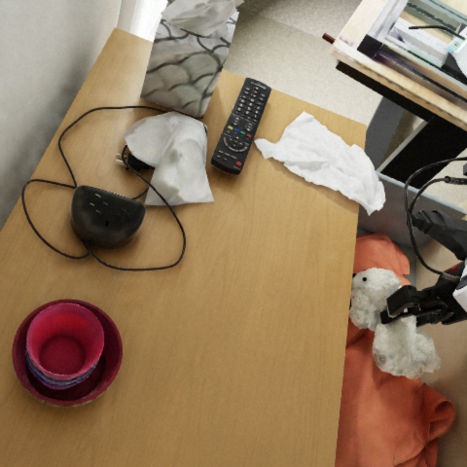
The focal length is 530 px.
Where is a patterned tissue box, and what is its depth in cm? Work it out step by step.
Location: (178, 64)
Edge pixels: (151, 46), (223, 66)
Size in pixels = √((223 − 151)² + (66 − 46)²) = 75 px
Real size ≈ 10.9 cm
Depth = focal length × real size ÷ size in pixels = 530 × 10.9 ÷ 75 = 77.0 cm
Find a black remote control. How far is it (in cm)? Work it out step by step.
Location: (250, 93)
Edge pixels: (227, 120), (255, 132)
Size in pixels = √((255 − 227)² + (132 − 120)²) = 30 px
Real size ≈ 4.9 cm
Depth = focal length × real size ÷ size in pixels = 530 × 4.9 ÷ 30 = 86.6 cm
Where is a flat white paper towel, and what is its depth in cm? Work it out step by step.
Location: (343, 161)
Edge pixels: (283, 133), (384, 189)
Size in pixels = √((384 − 283)² + (189 − 133)²) = 115 px
Real size ≈ 20.1 cm
Depth = focal length × real size ÷ size in pixels = 530 × 20.1 ÷ 115 = 92.6 cm
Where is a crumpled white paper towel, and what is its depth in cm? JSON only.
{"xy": [167, 133], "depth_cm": 79.5}
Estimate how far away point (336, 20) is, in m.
2.408
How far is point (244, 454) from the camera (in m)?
0.613
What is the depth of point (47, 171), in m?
0.749
